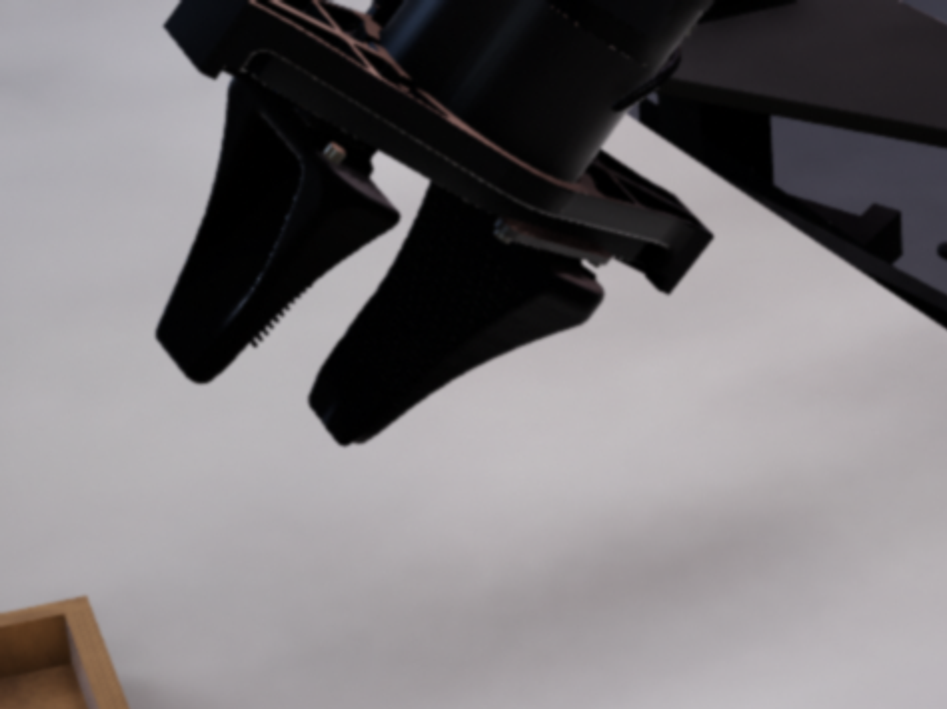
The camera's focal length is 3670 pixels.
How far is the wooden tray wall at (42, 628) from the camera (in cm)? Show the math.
True span ≈ 1.9 cm
Edge pixels: (38, 605), (50, 668)
Span in the image = √((50 - 38)² + (668 - 605)²) = 64 px
Depth = focal length × true span / span in the image = 3670 × 1.9 / 64 = 109.0 cm
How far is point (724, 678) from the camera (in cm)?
106.0
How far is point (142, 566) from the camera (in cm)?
114.3
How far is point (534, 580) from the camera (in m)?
1.119
